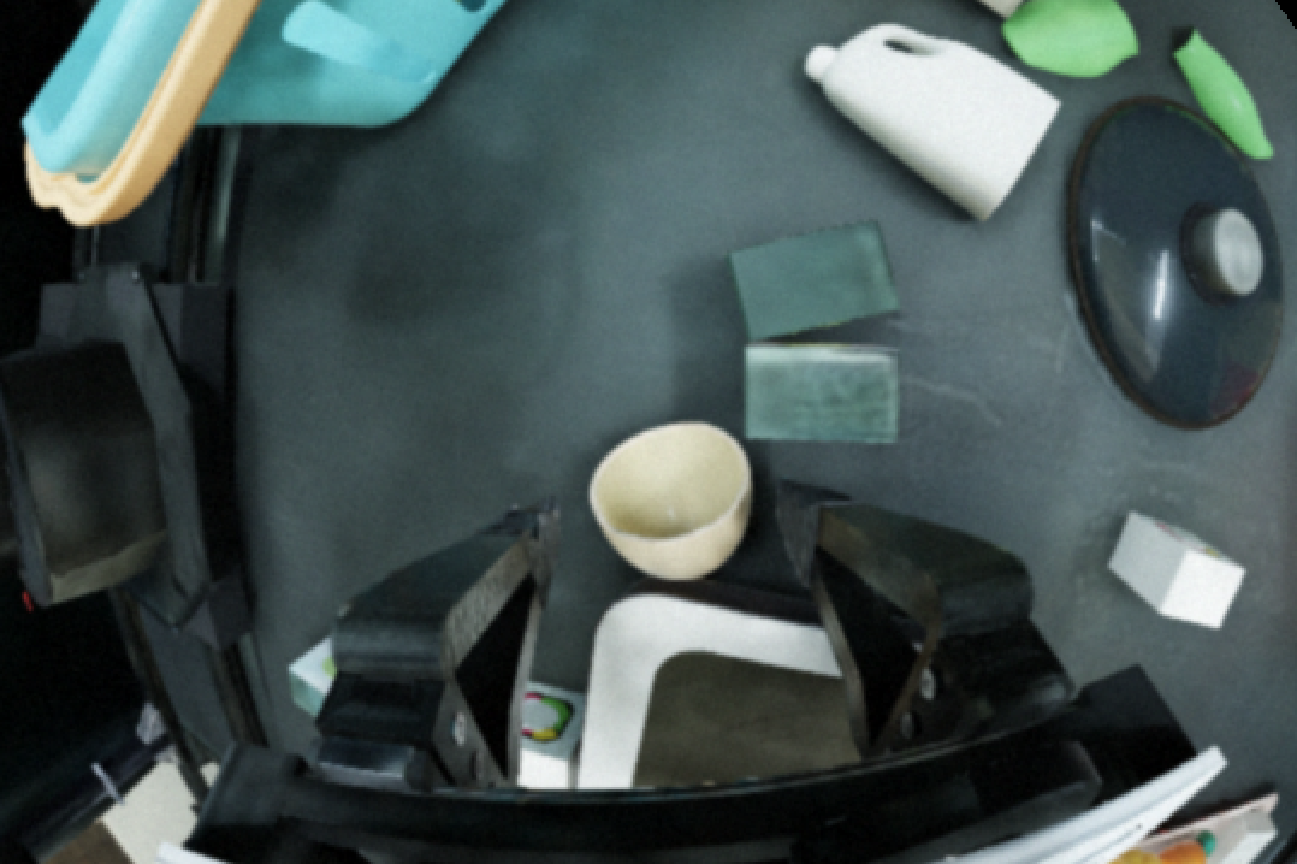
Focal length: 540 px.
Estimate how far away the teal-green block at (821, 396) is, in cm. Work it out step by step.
True size: about 2.2 cm
Edges: (820, 440), (823, 344)
Size in the image = sqrt((823 - 820)^2 + (440 - 344)^2) = 96 px
Distance from the camera = focal length * true size / size in the image = 540 * 2.2 / 96 = 12.4 cm
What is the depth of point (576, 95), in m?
0.15
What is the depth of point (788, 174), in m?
0.14
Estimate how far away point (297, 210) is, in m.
0.18
